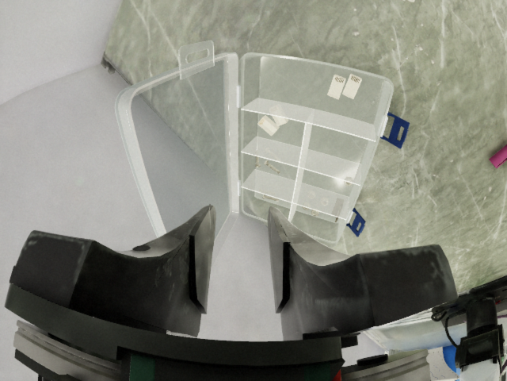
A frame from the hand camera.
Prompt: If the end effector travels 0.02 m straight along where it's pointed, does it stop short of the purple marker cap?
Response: yes

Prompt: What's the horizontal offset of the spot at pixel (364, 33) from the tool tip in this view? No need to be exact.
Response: 0.11 m to the right

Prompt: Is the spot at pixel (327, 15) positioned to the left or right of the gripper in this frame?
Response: right

